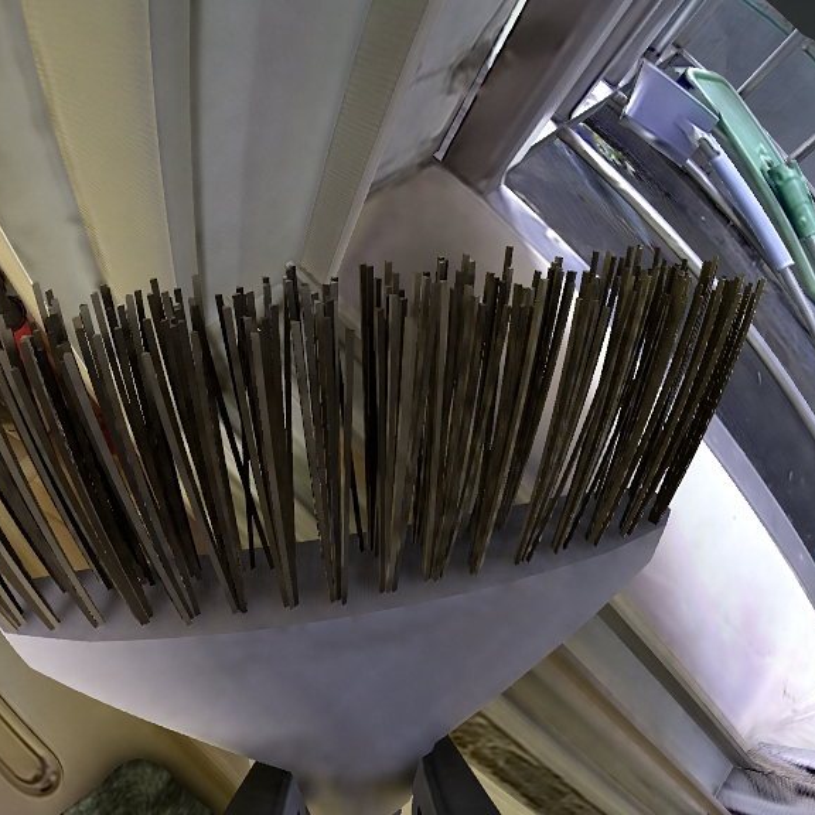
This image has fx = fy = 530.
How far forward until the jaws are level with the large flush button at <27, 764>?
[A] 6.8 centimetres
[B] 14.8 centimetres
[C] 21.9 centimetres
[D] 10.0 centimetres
D
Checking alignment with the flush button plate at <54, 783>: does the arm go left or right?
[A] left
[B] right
A
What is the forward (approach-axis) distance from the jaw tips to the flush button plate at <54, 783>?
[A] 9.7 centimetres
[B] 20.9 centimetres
A
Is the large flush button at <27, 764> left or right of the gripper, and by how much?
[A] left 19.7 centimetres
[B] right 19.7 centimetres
A
